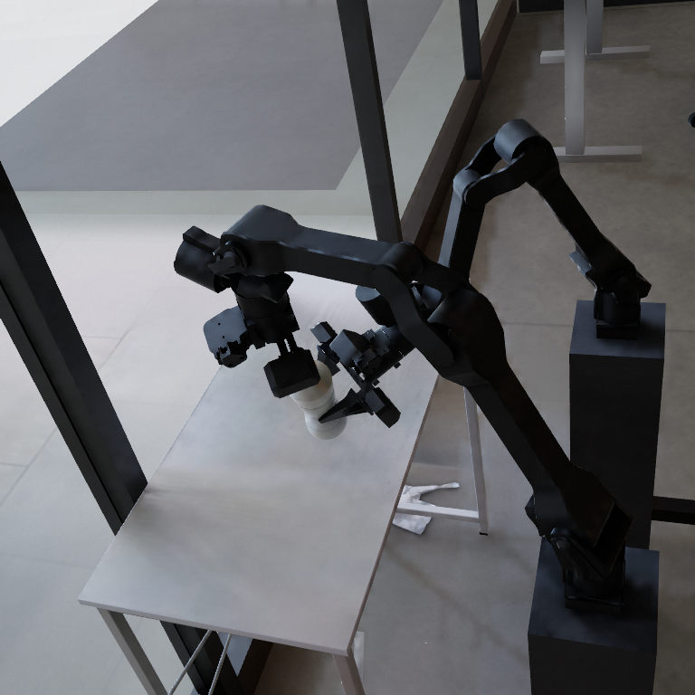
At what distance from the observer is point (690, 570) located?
6.291 ft

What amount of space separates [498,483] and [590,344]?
0.913m

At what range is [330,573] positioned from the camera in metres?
1.171

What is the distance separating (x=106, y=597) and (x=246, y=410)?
0.389 m

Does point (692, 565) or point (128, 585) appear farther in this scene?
point (692, 565)

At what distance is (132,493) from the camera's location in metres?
1.365

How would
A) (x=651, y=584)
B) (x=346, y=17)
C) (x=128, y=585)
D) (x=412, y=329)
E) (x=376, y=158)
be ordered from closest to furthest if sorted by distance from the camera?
(x=412, y=329) < (x=651, y=584) < (x=128, y=585) < (x=346, y=17) < (x=376, y=158)

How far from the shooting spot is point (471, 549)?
2058mm

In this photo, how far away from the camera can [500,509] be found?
2.138 meters

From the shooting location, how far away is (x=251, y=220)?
0.941 metres

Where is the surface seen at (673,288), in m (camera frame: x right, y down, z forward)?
(1.016, -0.185, 2.692)

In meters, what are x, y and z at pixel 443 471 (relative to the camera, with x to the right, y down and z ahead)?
(0.252, 0.326, 2.263)

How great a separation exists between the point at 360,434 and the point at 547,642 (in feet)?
1.551

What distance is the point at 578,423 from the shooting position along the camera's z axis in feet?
4.728

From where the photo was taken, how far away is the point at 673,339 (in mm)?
2509

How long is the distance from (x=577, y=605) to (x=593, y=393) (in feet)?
1.536

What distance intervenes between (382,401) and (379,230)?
1592mm

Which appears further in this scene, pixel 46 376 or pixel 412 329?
pixel 46 376

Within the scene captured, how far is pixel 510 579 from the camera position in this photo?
197.6 cm

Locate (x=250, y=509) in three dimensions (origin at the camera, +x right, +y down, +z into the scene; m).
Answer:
(-0.144, 0.241, 1.283)

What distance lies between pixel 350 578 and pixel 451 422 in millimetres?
1278

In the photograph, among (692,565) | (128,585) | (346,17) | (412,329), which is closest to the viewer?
(412,329)

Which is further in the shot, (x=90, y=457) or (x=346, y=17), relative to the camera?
(x=346, y=17)
